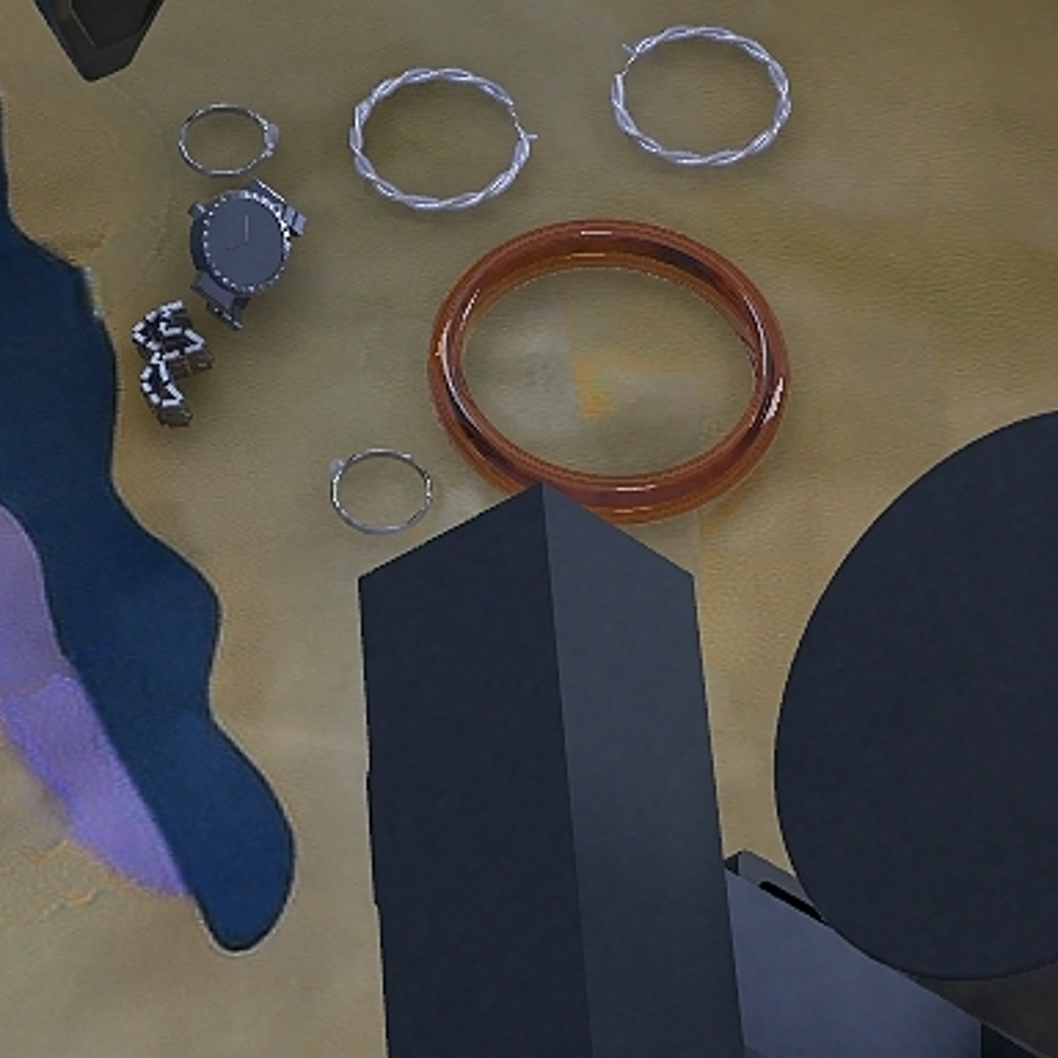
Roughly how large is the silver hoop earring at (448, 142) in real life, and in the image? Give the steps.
True size: about 3.9 cm
Edge pixels: (355, 109), (520, 168)
Size in pixels = sqrt((520 - 355)^2 + (168 - 109)^2) = 175 px
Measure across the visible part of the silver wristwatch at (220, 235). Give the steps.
True size: about 2.4 cm
Edge pixels: (187, 209), (278, 280)
Size in pixels = sqrt((278 - 187)^2 + (280 - 209)^2) = 115 px
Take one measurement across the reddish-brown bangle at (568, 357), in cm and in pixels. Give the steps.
True size: about 7.4 cm
Edge pixels: (435, 322), (784, 414)
Size in pixels = sqrt((784 - 435)^2 + (414 - 322)^2) = 361 px
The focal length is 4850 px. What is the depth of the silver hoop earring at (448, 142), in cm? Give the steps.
Distance from the camera = focal length * true size / size in pixels = 4850 * 3.9 / 175 = 108.1 cm
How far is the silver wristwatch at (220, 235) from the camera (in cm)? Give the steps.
Distance from the camera = focal length * true size / size in pixels = 4850 * 2.4 / 115 = 101.2 cm
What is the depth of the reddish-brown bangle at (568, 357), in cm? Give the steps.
Distance from the camera = focal length * true size / size in pixels = 4850 * 7.4 / 361 = 99.4 cm
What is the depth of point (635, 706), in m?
0.489
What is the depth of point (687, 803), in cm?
48.9
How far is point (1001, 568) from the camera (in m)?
0.454
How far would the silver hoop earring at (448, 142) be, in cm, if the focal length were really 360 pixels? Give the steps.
Distance from the camera = focal length * true size / size in pixels = 360 * 3.9 / 175 = 8.0 cm
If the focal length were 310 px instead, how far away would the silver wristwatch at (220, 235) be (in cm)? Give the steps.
Distance from the camera = focal length * true size / size in pixels = 310 * 2.4 / 115 = 6.5 cm
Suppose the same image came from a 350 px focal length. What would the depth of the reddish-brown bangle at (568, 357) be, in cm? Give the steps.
Distance from the camera = focal length * true size / size in pixels = 350 * 7.4 / 361 = 7.2 cm
